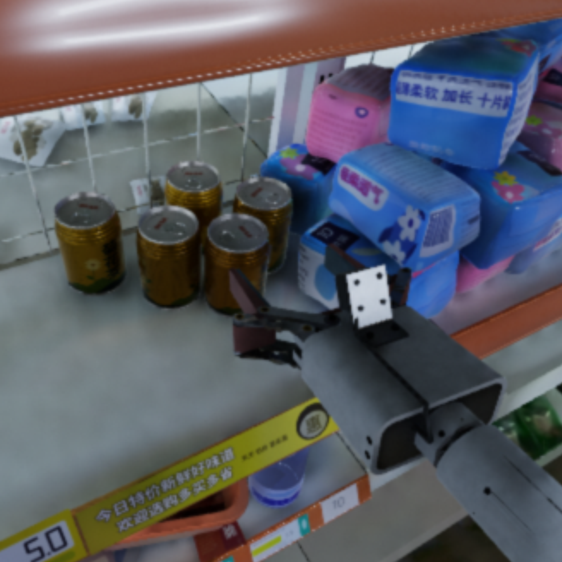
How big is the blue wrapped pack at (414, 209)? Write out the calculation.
Actual span: about 13.8 cm
Opposite edges: (345, 154), (462, 247)
Span in pixels = sqrt((462 - 345)^2 + (247 - 154)^2) = 149 px
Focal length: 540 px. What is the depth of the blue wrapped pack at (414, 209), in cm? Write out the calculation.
Depth = focal length * actual span / span in pixels = 540 * 13.8 / 149 = 50.0 cm
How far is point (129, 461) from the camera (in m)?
0.441
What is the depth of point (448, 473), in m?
0.261
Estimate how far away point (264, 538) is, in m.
0.738
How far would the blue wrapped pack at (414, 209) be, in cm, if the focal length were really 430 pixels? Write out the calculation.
Depth = focal length * actual span / span in pixels = 430 * 13.8 / 149 = 39.8 cm
